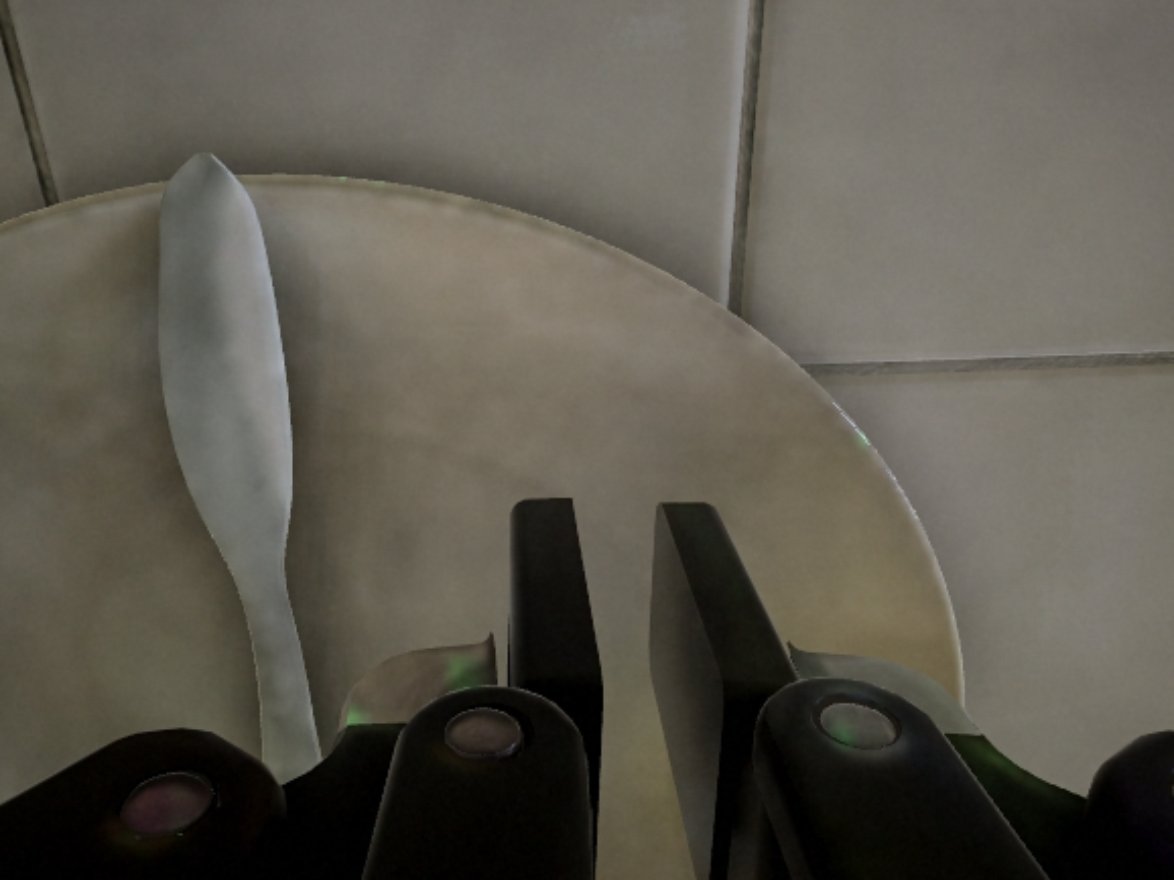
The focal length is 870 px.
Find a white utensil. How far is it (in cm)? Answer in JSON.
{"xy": [202, 299], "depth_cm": 11.6}
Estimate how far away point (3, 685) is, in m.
0.169
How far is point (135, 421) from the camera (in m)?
0.144
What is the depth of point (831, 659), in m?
0.070
